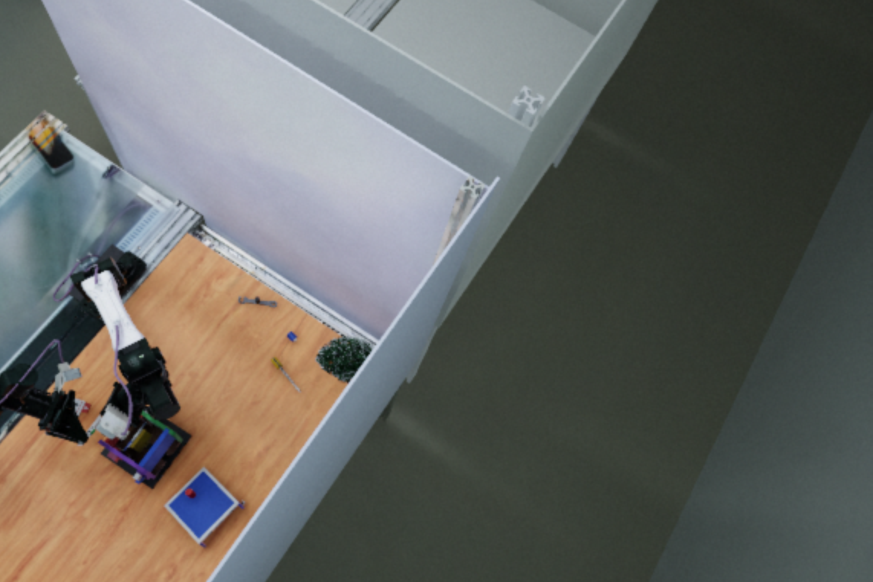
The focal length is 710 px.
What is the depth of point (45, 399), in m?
1.612
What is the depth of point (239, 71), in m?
1.274
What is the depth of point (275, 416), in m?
1.892
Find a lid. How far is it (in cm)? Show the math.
Pixel: (191, 507)
Edge pixels: (183, 527), (223, 487)
Span in pixels = √((223 - 183)² + (527 - 487)²) = 57 px
Actual span ≈ 13.3 cm
Distance = focal length · actual span / span in pixels = 710 · 13.3 / 57 = 165.7 cm
